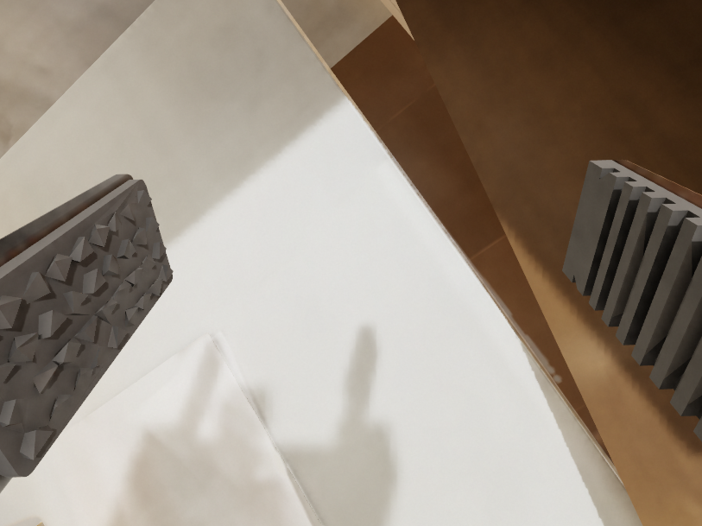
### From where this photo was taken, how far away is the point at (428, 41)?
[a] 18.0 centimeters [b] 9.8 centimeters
a

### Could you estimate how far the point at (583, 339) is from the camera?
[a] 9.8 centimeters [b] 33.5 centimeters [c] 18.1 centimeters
c

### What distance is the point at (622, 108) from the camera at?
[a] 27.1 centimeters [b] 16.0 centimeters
b

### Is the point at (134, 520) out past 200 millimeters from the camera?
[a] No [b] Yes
b

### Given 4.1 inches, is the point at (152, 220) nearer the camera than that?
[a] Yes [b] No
a

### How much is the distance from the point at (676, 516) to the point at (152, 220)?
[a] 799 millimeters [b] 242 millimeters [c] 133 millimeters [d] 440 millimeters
b

